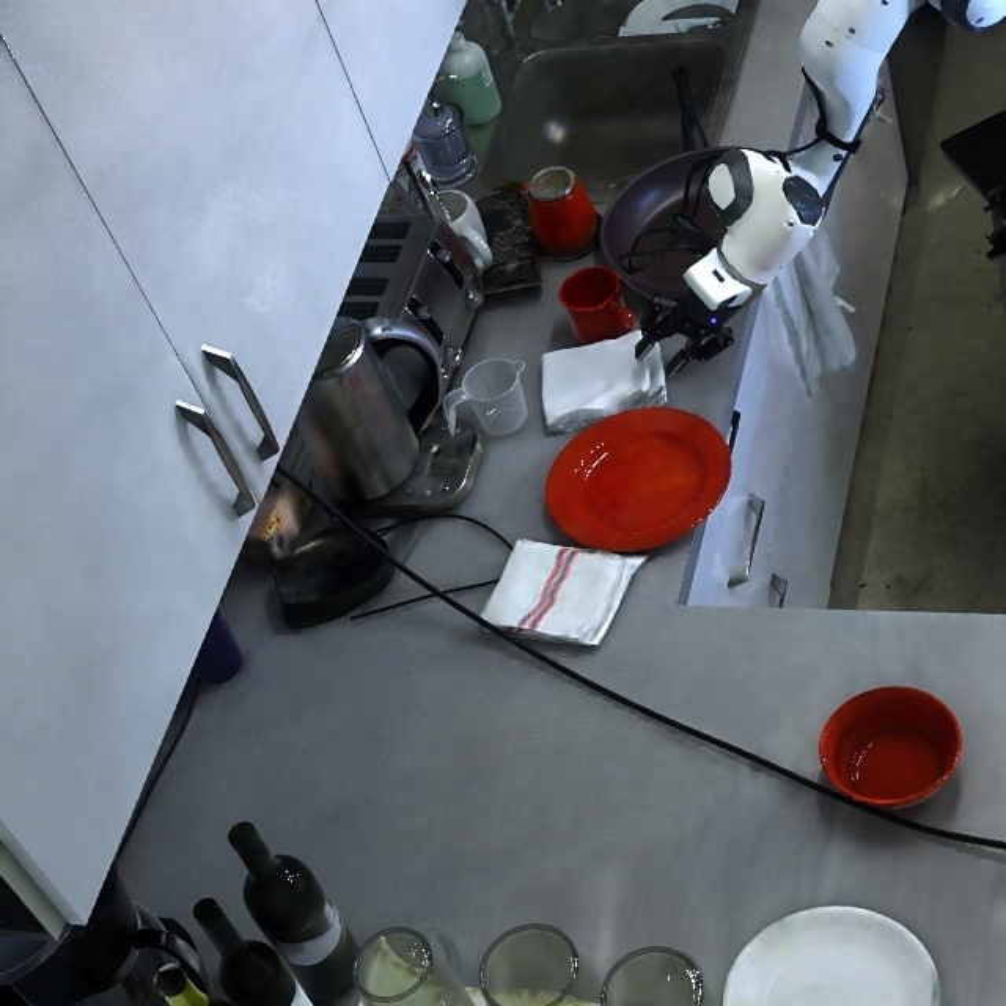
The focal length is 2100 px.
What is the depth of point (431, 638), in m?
2.78
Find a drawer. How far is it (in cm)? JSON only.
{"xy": [796, 569], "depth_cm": 346.0}
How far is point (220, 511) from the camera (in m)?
2.24
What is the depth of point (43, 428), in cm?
192.4
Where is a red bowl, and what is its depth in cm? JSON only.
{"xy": [917, 758], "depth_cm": 245.6}
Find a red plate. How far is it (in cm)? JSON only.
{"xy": [634, 483], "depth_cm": 286.5}
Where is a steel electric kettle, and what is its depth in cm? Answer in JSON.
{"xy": [348, 462], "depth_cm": 289.3}
